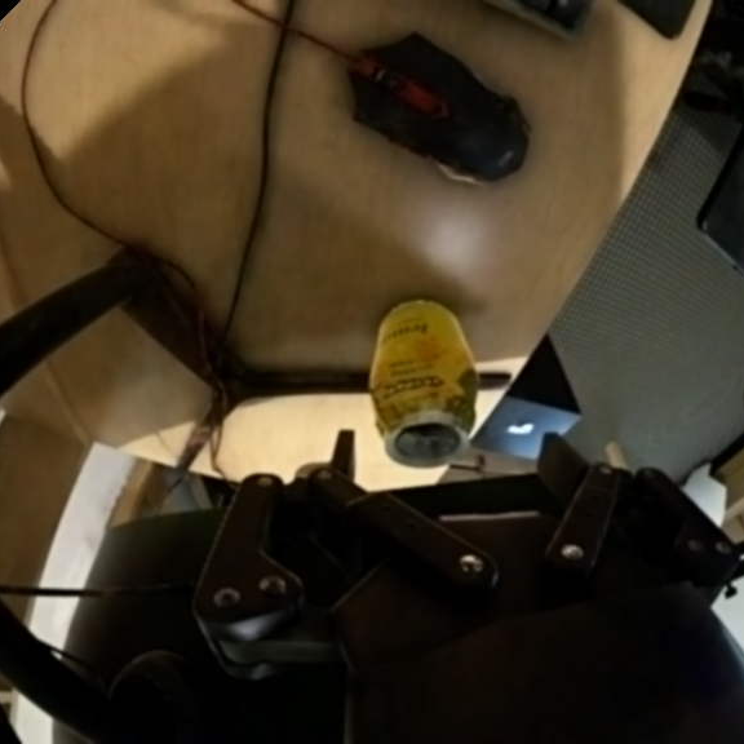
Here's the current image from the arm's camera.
How much must you move, and which ways, to put your fingers on the black computer mouse at (435, 101)? No need to be exact. Reply in plain English.
0 centimeters to the left, 17 centimeters up and 3 centimeters forward, gripper frame.
What is the projected distance from the fingertips to the black cable at (282, 48) along the approach direction? No need to be exact. Tell me briefly.
4 centimeters ahead.
right shift needed to reach the black cable at (282, 48)?
Nope
Across and up/down, how far is the yellow can at (428, 345) from where the TCP is pointing? No need to be exact. Reply in plain English.
0 centimeters to the left and 3 centimeters up in the gripper's own frame.
How far should the end effector advance along its axis to be level with the yellow can at (428, 345)? No need to be exact. Tell me briefly.
Estimated 9 centimeters.
